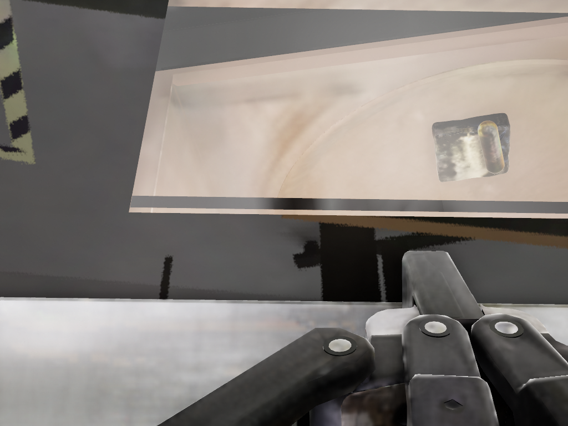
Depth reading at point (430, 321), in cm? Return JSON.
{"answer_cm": 12.6}
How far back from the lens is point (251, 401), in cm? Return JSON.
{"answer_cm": 10.5}
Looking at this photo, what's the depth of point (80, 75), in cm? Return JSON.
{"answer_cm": 23.4}
